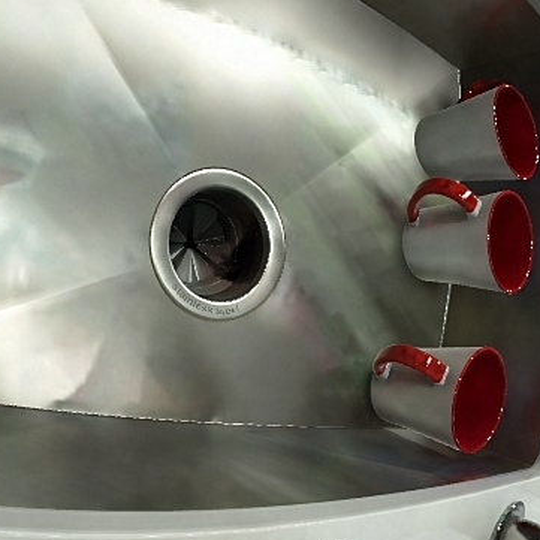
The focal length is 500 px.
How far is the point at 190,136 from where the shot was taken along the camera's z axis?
36.3cm

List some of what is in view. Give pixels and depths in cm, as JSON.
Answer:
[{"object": "red white mug", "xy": [448, 398], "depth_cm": 37.6}]

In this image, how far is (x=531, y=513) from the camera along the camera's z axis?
365 mm

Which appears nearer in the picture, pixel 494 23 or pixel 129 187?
pixel 129 187

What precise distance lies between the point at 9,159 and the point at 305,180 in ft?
0.791

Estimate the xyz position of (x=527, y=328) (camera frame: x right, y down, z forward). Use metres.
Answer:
(0.253, 0.051, 0.446)

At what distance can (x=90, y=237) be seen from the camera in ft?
1.046

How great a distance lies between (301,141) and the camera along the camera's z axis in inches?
16.61

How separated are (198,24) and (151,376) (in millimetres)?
272

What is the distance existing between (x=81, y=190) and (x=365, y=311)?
0.906ft

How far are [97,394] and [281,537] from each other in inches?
6.74

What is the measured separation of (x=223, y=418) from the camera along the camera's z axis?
14.56 inches

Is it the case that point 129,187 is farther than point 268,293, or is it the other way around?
point 268,293

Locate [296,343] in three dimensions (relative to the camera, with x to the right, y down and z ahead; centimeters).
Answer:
(2.3, 6.1, 41.9)

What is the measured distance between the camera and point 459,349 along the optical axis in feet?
1.341

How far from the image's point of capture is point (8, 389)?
278mm

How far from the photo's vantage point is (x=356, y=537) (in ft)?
0.753

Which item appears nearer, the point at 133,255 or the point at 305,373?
the point at 133,255
